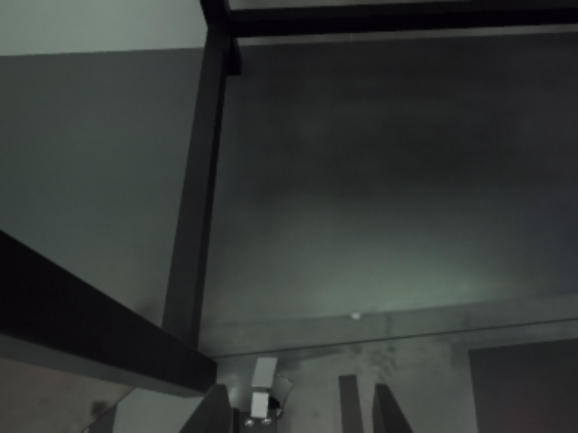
<question>Compute the depth of pixel <547, 89> in camera coordinates. Measure in cm. Digits only.</question>
<answer>86.8</answer>
<question>how far pixel <571, 56> from pixel <547, 89>
Measure in cm. Digits only.</question>
<answer>14.7</answer>
<question>Which is closer to the camera if you compare pixel <151, 257> and pixel <547, 400>?</question>
<answer>pixel <547, 400></answer>
<question>Please tell me the depth of pixel <571, 56> as seen from the camera. Measure in cm. Digits only.</question>
<answer>91.4</answer>
<question>Which is at a greater distance from the camera, pixel <158, 302> or pixel <322, 139>?</question>
<answer>pixel <322, 139></answer>
<question>Tell me the distance from the viewpoint to pixel <489, 166>. Measure in cm. Digits only.</question>
<answer>77.8</answer>
<question>From pixel <151, 257>, how far is pixel <322, 139> in cm? Digits only.</question>
<answer>42.1</answer>
